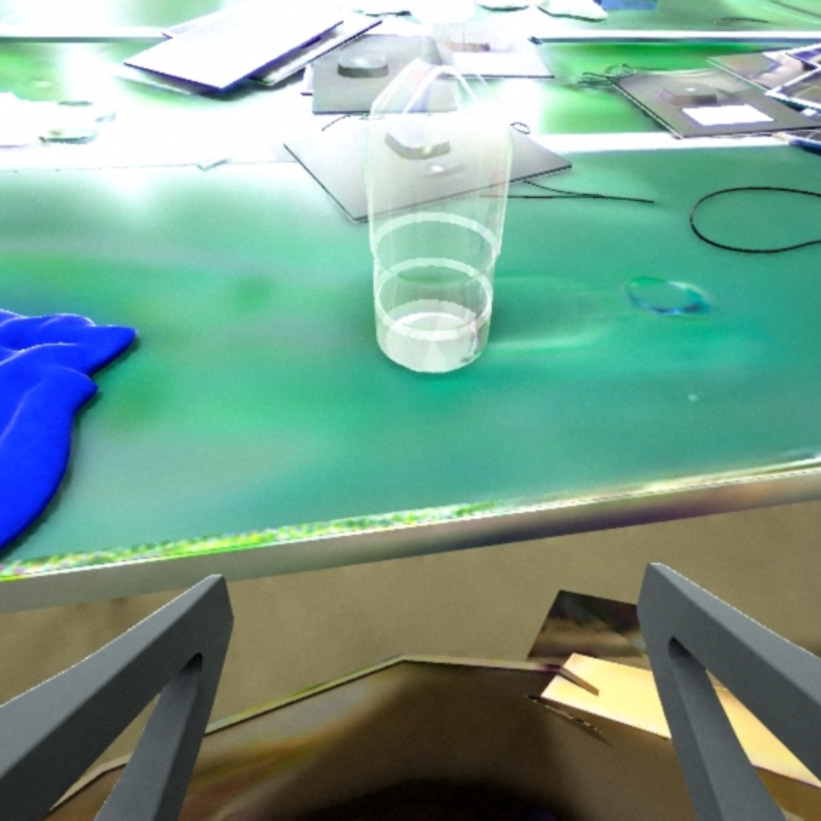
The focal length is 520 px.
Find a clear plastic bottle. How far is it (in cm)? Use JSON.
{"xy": [432, 114], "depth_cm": 21.2}
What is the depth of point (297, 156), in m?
0.492
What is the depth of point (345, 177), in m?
0.467
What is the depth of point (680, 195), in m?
0.483
